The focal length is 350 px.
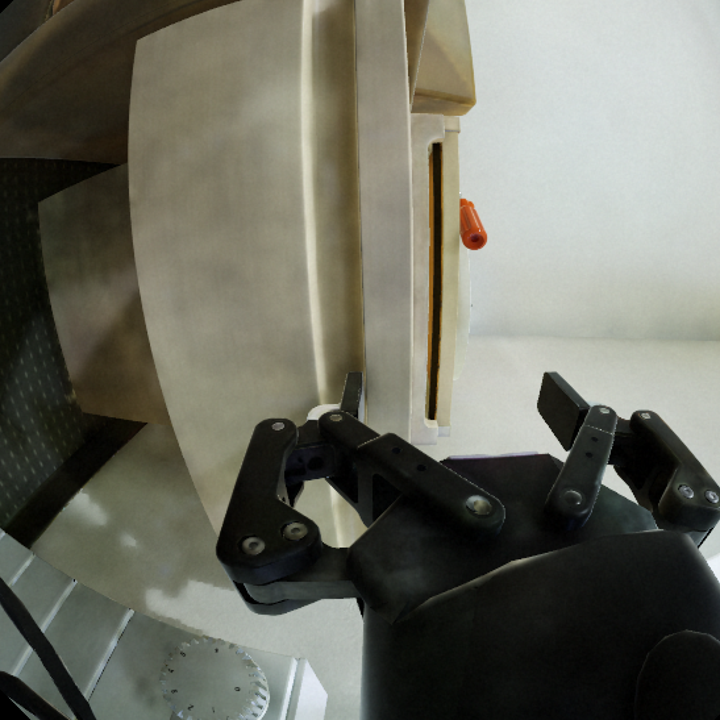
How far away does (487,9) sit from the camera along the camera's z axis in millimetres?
674

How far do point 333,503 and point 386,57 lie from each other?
22.4 cm

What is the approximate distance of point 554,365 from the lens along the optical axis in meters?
0.876

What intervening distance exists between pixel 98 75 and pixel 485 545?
0.469 meters

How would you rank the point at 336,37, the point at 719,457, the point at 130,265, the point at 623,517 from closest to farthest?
the point at 623,517
the point at 336,37
the point at 130,265
the point at 719,457

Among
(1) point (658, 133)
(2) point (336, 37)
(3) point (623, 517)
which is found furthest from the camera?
(1) point (658, 133)

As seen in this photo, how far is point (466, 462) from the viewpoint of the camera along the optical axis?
0.302 feet

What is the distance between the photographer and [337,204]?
138mm

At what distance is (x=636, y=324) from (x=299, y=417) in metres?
1.417

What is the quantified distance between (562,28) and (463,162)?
0.715 metres

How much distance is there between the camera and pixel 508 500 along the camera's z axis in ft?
0.252

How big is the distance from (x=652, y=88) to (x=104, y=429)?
80.29 inches

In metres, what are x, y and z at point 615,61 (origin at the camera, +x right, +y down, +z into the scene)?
(0.914, -1.080, 0.660)

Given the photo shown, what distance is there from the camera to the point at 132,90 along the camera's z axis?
0.110 meters

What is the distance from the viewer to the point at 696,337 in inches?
39.95

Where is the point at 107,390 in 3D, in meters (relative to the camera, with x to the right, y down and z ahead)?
(-0.418, 0.052, 0.467)

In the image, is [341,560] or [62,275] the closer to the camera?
[341,560]

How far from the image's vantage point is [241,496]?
0.258 ft

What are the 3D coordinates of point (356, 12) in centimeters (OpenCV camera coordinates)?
(-0.4, -14.4, 9.2)

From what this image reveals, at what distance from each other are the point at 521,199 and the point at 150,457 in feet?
3.975

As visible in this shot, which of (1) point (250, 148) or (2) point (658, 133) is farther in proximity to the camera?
(2) point (658, 133)

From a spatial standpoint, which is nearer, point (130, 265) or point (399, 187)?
point (399, 187)

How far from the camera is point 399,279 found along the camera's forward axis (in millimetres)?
137
